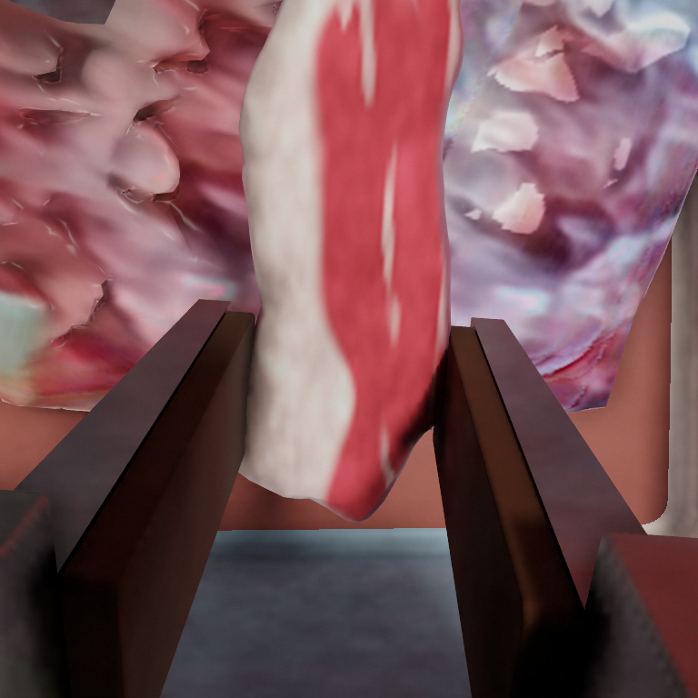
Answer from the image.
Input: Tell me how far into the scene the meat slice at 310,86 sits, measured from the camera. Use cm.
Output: Approx. 6.3 centimetres
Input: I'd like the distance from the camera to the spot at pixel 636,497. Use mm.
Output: Approx. 194 millimetres
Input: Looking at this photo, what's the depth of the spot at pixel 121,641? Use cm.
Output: Approx. 3.9 centimetres
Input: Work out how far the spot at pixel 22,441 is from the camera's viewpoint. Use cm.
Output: Approx. 19.6 centimetres
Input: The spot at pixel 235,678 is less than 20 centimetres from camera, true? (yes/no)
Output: Yes
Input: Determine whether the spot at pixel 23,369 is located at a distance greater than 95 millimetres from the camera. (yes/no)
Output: Yes
